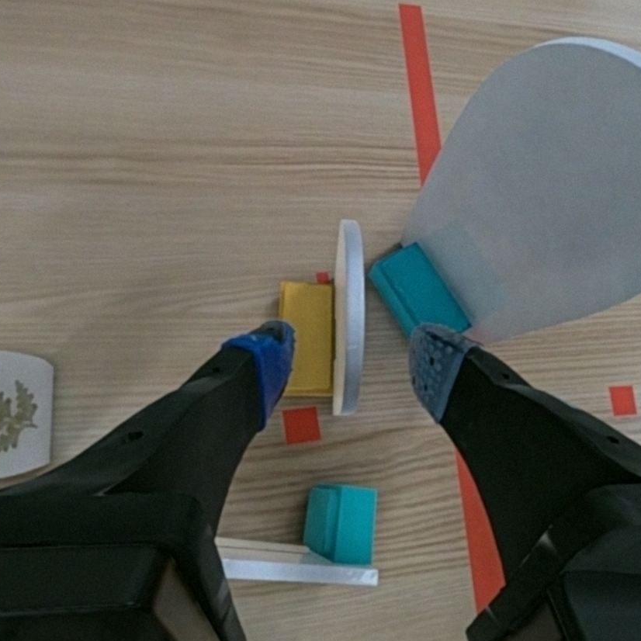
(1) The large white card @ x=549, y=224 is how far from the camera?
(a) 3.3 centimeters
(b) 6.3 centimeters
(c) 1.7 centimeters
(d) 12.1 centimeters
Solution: d
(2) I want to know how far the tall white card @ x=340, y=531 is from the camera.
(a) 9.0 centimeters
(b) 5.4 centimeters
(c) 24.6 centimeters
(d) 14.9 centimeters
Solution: d
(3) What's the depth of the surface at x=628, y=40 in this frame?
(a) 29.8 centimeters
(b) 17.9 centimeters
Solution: a
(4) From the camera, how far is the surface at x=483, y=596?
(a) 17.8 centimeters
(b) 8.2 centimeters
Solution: a
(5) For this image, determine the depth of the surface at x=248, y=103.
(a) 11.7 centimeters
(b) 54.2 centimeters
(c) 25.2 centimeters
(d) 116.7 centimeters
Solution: c
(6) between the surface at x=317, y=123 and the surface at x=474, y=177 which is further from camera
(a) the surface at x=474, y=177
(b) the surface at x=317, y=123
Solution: b
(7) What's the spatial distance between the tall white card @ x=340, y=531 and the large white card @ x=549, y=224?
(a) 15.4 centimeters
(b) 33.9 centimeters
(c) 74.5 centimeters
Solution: a
